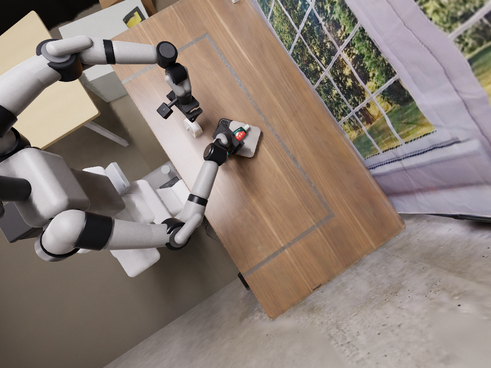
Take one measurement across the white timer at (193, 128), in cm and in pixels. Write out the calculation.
True size ≈ 9.8 cm
Opposite edges: (185, 118), (199, 135)
Size in pixels = √((199 − 185)² + (135 − 118)²) = 22 px
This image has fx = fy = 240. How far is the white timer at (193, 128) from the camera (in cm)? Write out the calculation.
Distance from the camera = focal length × true size / size in pixels = 240 × 9.8 / 22 = 106.9 cm
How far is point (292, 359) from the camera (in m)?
0.765
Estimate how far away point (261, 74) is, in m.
1.140
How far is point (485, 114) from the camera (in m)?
0.577
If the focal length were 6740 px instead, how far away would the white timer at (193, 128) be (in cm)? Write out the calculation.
Distance from the camera = focal length × true size / size in pixels = 6740 × 9.8 / 22 = 3002.4 cm
